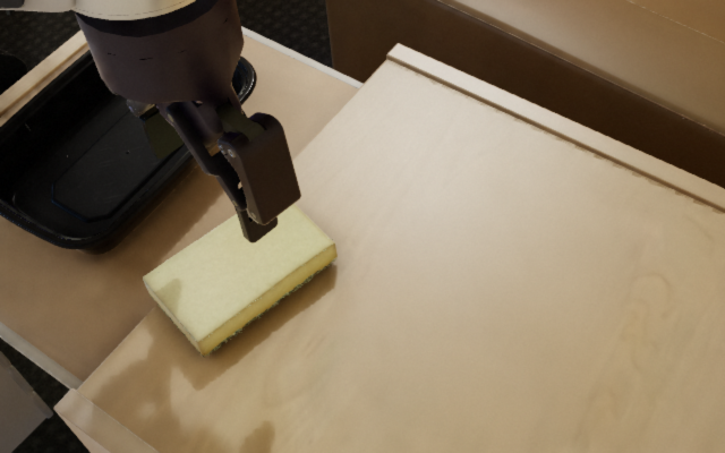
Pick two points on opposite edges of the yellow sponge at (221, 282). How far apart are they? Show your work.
Physical size ≈ 11.6 cm
Edges: (171, 320), (308, 217)
Apparent size = √((308 - 171)² + (320 - 217)²) = 171 px
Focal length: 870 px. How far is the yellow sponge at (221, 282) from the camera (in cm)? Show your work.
Distance = focal length × physical size / apparent size = 870 × 11.6 / 171 = 59.0 cm
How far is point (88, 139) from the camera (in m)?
0.738
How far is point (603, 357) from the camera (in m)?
0.560
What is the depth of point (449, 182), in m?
0.647
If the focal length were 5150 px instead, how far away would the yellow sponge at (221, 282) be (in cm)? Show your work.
Distance = focal length × physical size / apparent size = 5150 × 11.6 / 171 = 349.4 cm
